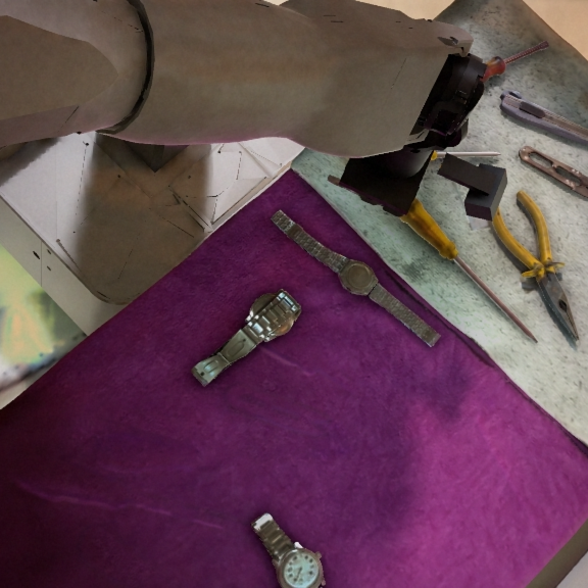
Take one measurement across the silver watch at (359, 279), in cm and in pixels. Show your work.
Real size ≈ 20.0 cm
Endpoints: (277, 211), (435, 342)
Size in pixels = √((435 − 277)² + (342 − 211)²) = 205 px
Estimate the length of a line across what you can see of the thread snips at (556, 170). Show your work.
Real size ≈ 7.9 cm
Endpoints: (518, 150), (586, 186)
Size in pixels = √((586 − 518)² + (186 − 150)²) = 77 px
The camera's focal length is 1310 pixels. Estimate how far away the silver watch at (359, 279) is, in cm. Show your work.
Distance from the camera = focal length × real size ÷ size in pixels = 1310 × 20.0 ÷ 205 = 127.8 cm
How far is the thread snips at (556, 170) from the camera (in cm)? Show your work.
Distance from the camera = focal length × real size ÷ size in pixels = 1310 × 7.9 ÷ 77 = 134.4 cm
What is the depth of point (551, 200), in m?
1.343
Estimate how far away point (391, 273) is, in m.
1.290
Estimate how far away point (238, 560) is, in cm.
117.2
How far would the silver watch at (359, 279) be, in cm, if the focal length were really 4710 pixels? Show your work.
Distance from the camera = focal length × real size ÷ size in pixels = 4710 × 20.0 ÷ 205 = 459.5 cm
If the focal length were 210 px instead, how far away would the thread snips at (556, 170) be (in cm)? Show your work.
Distance from the camera = focal length × real size ÷ size in pixels = 210 × 7.9 ÷ 77 = 21.5 cm
